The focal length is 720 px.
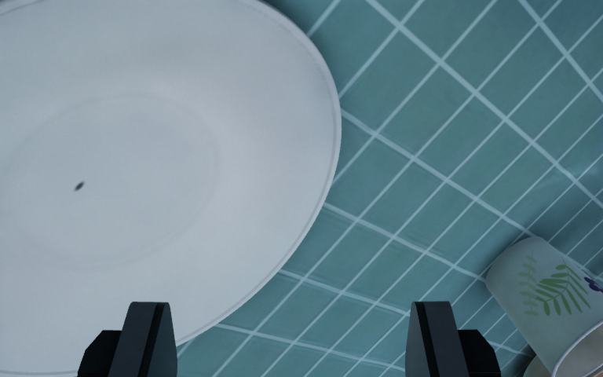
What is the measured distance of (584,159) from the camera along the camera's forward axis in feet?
1.58

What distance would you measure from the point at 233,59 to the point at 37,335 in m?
0.16

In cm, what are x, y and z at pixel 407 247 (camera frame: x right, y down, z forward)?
(6.6, 3.7, 44.9)

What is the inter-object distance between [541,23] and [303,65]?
0.15 metres

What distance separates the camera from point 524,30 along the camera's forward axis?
370 mm

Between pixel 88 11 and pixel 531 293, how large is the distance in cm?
35.9

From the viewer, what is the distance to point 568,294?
0.47 m

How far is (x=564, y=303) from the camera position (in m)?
0.47

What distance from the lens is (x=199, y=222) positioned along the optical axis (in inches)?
13.52

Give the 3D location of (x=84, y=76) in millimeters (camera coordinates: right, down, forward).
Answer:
(-79, -41, 263)

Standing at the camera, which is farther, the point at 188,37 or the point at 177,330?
the point at 177,330

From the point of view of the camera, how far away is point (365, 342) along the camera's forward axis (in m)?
0.50

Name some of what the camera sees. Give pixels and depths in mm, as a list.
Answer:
- white paper cup (542, 298): 480 mm

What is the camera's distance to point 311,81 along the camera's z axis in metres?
0.30

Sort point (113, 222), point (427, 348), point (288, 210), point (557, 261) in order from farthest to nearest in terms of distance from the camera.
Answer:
point (557, 261), point (288, 210), point (113, 222), point (427, 348)

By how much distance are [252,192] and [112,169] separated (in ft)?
0.23

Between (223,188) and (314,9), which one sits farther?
(223,188)

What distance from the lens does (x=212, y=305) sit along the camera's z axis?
0.37 m
